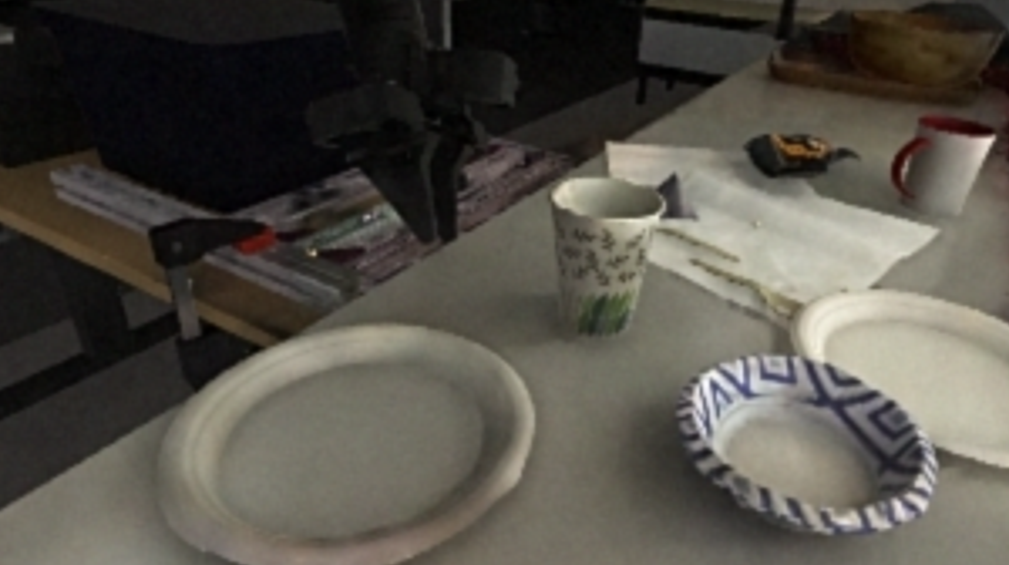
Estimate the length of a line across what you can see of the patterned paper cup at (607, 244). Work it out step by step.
True size ≈ 13.4 cm
Opposite edges: (607, 178), (607, 338)
Size in pixels = 338 − 178 = 160 px
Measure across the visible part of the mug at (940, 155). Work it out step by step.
True size ≈ 13.6 cm
Opposite edges: (914, 211), (959, 117)
Size in pixels = √((959 − 914)² + (211 − 117)²) = 104 px
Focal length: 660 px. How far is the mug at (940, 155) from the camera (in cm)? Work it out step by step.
Distance from the camera = focal length × true size ÷ size in pixels = 660 × 13.6 ÷ 104 = 86.3 cm
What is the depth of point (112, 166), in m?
0.953
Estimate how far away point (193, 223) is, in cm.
64.0
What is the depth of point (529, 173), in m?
0.967
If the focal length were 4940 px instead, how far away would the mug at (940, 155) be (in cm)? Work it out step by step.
Distance from the camera = focal length × true size ÷ size in pixels = 4940 × 13.6 ÷ 104 = 646.0 cm
